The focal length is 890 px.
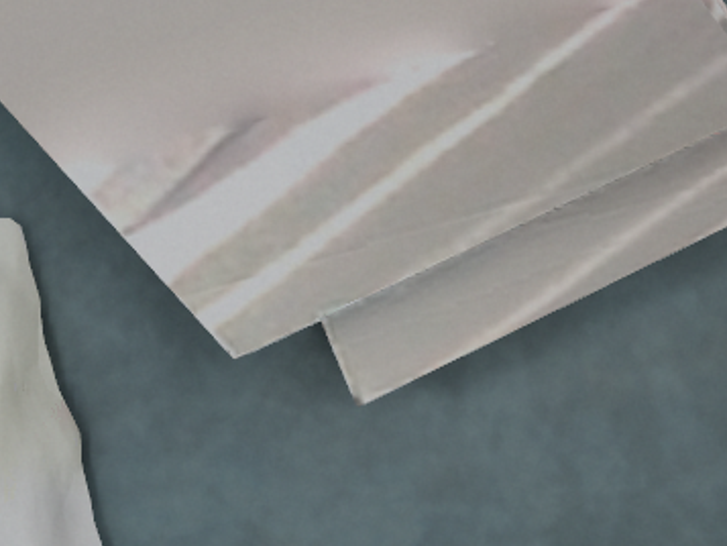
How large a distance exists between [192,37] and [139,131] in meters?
0.026

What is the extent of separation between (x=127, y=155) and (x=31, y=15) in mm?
44

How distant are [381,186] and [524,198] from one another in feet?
0.105

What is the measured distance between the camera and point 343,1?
0.211 meters

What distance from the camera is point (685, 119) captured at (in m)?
0.213

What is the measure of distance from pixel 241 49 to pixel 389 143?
0.042 m

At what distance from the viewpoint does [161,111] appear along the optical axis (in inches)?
8.06

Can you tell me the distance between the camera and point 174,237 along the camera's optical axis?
0.201m

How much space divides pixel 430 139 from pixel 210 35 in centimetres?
5.8

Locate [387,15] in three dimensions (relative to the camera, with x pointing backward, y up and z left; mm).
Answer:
(-211, 61, -6)

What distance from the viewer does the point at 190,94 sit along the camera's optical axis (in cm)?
20.6

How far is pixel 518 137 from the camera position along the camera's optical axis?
0.688 feet

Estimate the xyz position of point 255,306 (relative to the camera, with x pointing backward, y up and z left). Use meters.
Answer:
(-0.201, -0.007, 0.024)

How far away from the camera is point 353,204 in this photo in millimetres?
205

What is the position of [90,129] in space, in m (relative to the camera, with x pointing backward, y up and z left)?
(-0.203, 0.034, 0.064)

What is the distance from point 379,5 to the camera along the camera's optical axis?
0.212 metres

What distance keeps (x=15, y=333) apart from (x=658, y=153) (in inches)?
6.88

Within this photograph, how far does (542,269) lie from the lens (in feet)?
0.708
